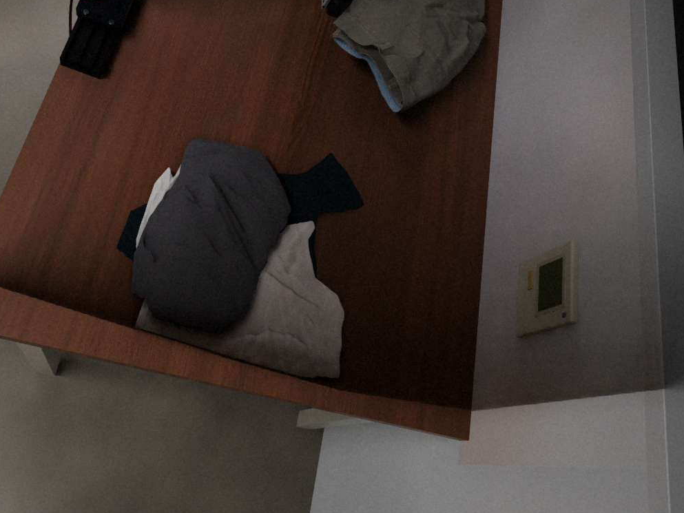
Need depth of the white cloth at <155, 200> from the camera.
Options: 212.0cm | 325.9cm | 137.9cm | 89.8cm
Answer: 89.8cm
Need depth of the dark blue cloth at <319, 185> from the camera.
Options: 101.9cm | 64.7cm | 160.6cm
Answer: 101.9cm
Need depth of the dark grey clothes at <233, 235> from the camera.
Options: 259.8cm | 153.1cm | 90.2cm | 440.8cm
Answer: 90.2cm
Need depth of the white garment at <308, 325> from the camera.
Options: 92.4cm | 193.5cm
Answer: 92.4cm
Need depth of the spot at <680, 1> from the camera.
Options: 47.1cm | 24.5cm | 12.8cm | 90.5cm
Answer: 90.5cm
